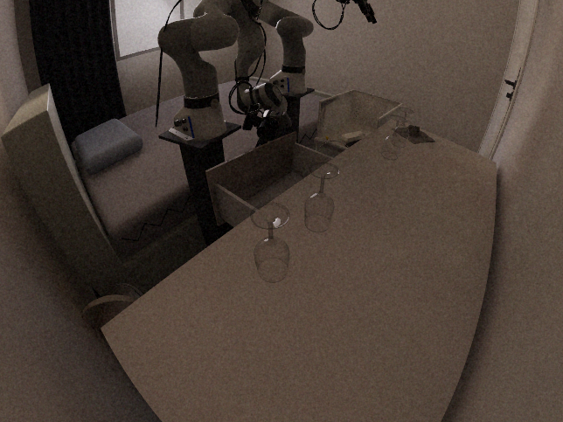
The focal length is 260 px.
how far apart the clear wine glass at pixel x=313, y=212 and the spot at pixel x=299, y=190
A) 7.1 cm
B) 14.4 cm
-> B
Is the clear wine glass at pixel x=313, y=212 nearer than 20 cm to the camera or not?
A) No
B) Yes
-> A
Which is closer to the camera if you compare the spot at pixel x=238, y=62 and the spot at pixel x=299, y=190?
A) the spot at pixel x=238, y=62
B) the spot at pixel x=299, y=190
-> B
